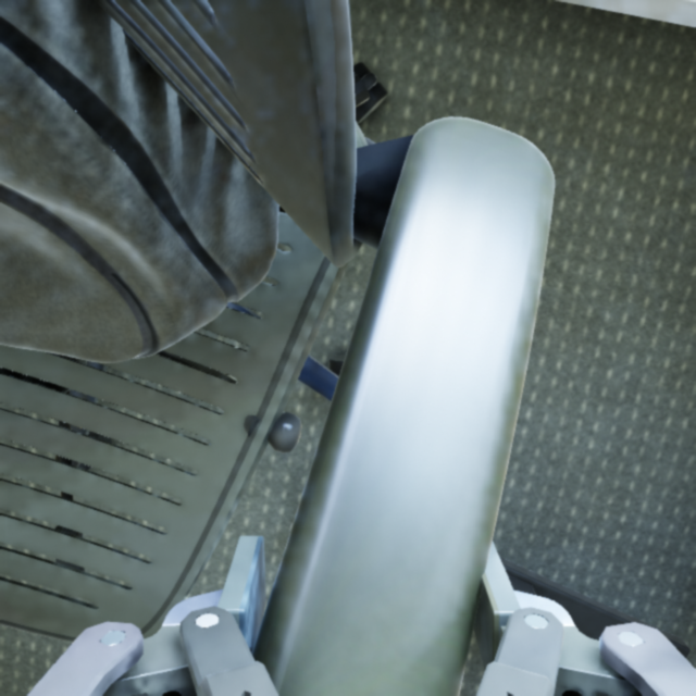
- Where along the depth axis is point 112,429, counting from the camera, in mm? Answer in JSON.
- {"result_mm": 507}
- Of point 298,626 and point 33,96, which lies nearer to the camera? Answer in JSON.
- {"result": "point 298,626"}
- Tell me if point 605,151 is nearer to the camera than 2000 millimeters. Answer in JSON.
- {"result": true}
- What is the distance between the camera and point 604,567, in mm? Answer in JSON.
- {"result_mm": 1014}
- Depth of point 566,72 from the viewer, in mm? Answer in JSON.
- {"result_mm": 871}
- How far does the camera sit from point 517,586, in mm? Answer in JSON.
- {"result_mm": 902}
